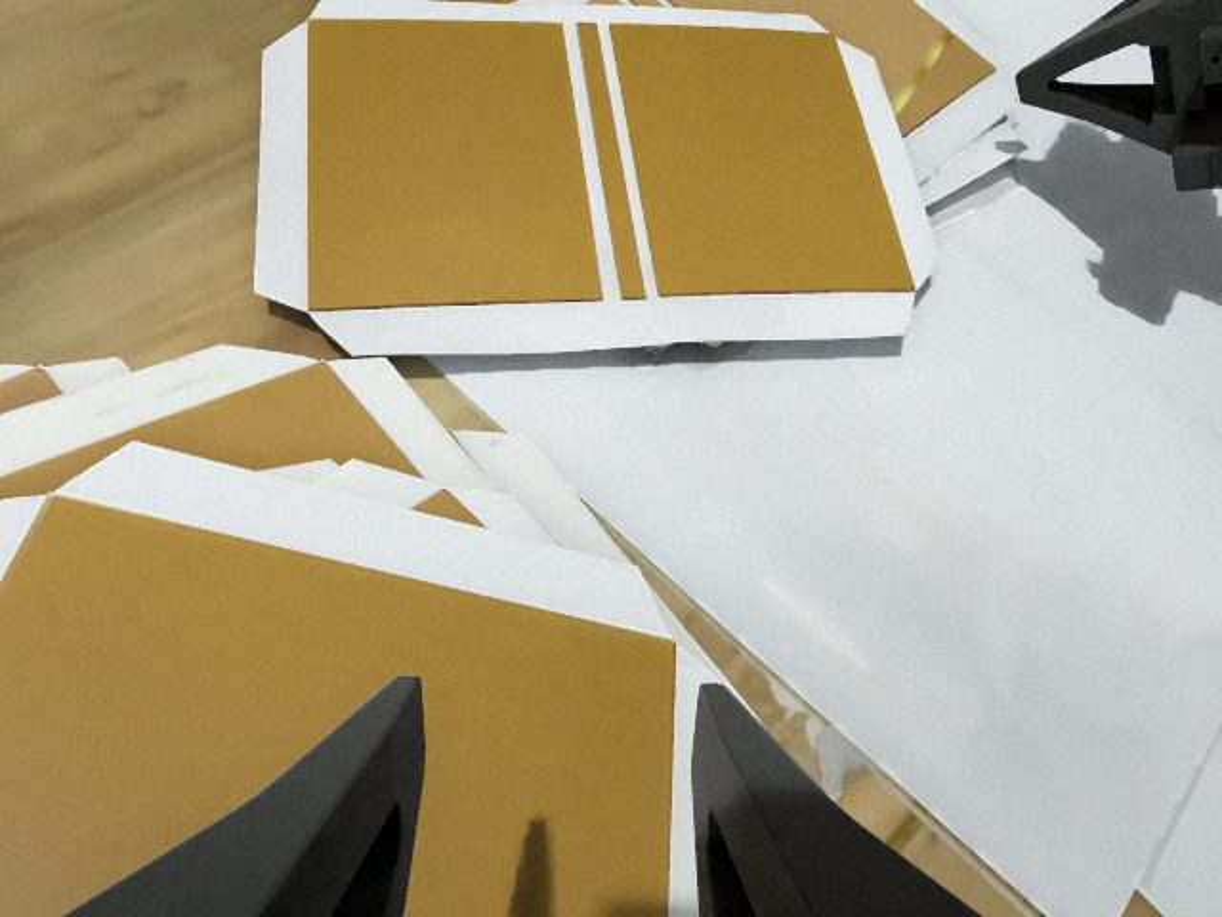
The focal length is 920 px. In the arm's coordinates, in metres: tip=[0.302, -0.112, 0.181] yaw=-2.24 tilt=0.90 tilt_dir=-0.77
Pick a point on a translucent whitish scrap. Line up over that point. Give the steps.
Translucent whitish scrap: at (842, 761)
Where the gripper would land: (506, 793)
Offset right in the picture ≈ 0.127 m
Offset up in the picture ≈ 0.024 m
Picture right, in the arm's axes = (cos(yaw), sin(yaw)) = (cos(-2.24), sin(-2.24)) = (-0.620, -0.784)
Picture up, in the arm's axes = (-sin(yaw), cos(yaw)) = (0.784, -0.620)
Move = offset right × picture right + offset up × picture up = 0.127 × (-0.620, -0.784) + 0.024 × (0.784, -0.620) = (-0.060, -0.114) m
New position = tip + move = (0.302, -0.112) + (-0.060, -0.114) = (0.242, -0.226) m
Length of the move = √((-0.060)² + (-0.114)²) = 0.129 m
Lined up to begin with (within 0.02 m)? 0.129 ≥ 0.02, so no
